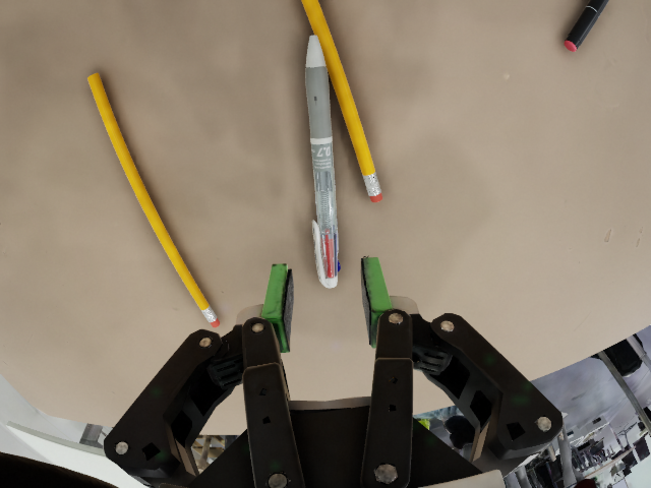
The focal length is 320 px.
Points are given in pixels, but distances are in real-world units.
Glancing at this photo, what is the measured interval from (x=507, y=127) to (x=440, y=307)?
0.437ft

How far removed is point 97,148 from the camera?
6.00 inches

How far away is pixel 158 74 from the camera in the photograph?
13.5 cm

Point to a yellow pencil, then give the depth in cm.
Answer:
[157,228], 17.4 cm

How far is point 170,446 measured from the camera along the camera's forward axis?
0.070 m

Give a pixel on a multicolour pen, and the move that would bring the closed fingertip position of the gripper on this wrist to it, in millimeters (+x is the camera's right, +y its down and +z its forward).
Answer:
(319, 229), offset (-4, -25, 21)

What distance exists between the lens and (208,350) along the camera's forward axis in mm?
104

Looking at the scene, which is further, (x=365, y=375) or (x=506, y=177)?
(x=365, y=375)

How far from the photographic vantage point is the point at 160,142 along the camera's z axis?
0.155 m

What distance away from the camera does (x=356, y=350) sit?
0.242 metres

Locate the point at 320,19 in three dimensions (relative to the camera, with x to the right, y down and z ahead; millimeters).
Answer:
(-2, -102, 121)

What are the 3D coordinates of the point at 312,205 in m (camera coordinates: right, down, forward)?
(-0.007, -0.021, 0.178)

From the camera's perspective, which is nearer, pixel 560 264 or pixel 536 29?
pixel 536 29

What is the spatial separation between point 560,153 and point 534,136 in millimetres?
27

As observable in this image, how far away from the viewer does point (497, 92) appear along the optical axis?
0.144 meters

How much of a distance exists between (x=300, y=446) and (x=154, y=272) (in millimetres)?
172

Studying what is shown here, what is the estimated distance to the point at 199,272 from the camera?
0.200 meters

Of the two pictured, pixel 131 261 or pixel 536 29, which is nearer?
pixel 536 29

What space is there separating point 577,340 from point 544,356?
0.147 ft
